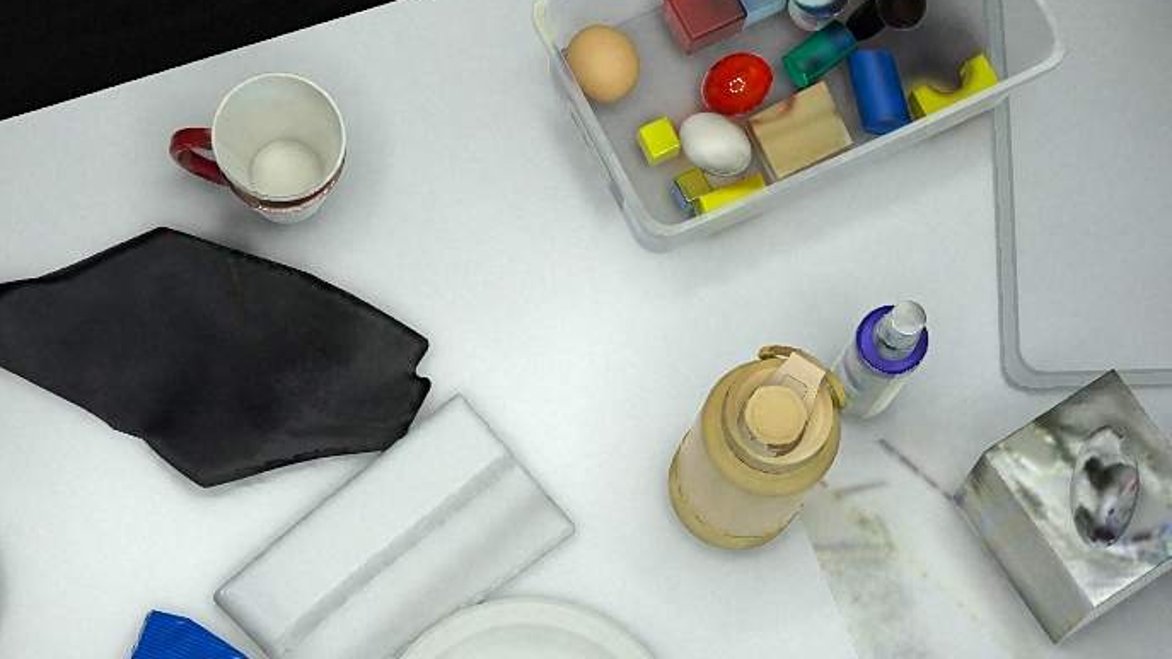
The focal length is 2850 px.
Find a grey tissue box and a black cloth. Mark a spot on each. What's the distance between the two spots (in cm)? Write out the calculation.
Grey tissue box: pixel (1072, 524), depth ≈ 188.4 cm
Black cloth: pixel (133, 350), depth ≈ 200.5 cm
Offset in the image plane ≈ 64.5 cm
Depth offset = 200.5 − 188.4 = 12.1 cm
Total distance = √(offset in the image plane² + depth offset²) = √(64.5² + 12.1²) = 65.6 cm
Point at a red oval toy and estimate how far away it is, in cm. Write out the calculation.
Pixel: (729, 82)
Edge pixels: (711, 109), (763, 58)
Span in pixels = √((763 − 711)² + (109 − 58)²) = 73 px
True span ≈ 5.3 cm
Distance = focal length × true span / span in pixels = 2850 × 5.3 / 73 = 206.9 cm
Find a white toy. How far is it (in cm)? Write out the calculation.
Pixel: (725, 137)
Edge pixels: (684, 122), (747, 167)
Span in pixels = √((747 − 684)² + (167 − 122)²) = 77 px
True span ≈ 5.6 cm
Distance = focal length × true span / span in pixels = 2850 × 5.6 / 77 = 207.3 cm
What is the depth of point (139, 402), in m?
2.002
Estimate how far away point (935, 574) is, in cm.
200.7
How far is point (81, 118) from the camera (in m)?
2.067
